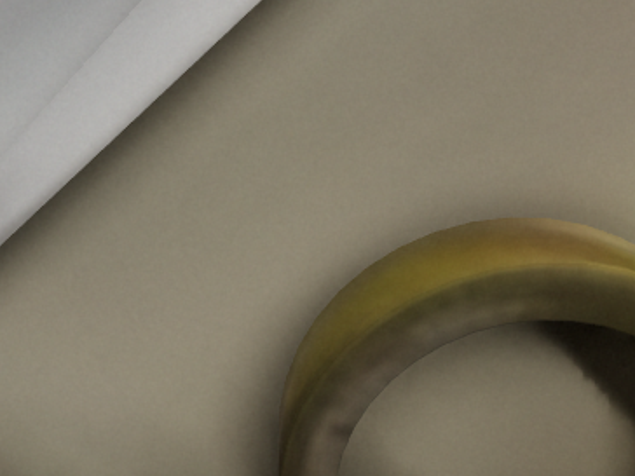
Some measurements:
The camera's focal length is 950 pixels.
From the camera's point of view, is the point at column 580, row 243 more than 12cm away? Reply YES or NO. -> YES
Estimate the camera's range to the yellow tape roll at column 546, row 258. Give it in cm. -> Maybe 15.9cm.
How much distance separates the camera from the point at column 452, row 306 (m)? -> About 0.158m.
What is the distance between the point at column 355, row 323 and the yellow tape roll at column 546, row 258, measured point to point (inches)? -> The distance is about 1.3in.
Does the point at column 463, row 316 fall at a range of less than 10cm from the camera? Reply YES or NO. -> NO
